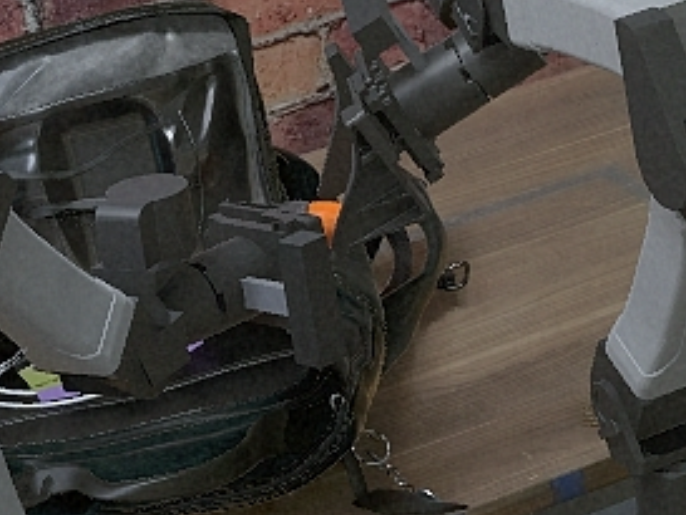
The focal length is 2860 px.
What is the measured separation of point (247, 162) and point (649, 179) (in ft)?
1.786

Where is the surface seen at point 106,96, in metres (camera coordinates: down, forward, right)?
(-0.126, 2.249, -0.185)

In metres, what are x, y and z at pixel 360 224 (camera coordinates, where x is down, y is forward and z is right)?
(-0.024, 2.080, 0.013)

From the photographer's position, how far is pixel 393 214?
2.077 meters

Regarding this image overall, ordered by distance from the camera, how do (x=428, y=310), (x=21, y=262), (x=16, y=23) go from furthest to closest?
(x=16, y=23) > (x=428, y=310) > (x=21, y=262)

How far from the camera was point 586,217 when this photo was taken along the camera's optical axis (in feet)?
8.437

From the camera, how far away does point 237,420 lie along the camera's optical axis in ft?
6.937

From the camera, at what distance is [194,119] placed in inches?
89.22

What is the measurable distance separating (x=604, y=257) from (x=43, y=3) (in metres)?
0.586

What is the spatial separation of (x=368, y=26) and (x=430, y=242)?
47.5 cm

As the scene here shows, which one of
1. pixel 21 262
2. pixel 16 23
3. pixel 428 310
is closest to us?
pixel 21 262

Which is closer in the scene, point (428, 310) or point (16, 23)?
point (428, 310)

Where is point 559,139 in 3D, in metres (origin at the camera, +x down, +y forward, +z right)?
(-0.114, 2.748, 0.208)

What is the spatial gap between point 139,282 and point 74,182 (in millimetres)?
338

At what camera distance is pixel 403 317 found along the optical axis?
2.379 meters

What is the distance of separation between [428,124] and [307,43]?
761 millimetres

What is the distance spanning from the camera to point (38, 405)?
222.8 cm

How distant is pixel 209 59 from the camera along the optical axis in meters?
2.283

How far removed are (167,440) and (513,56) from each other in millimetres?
381

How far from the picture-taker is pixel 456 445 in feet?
7.276

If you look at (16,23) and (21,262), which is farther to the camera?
(16,23)

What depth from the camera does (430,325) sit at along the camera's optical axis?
7.938ft
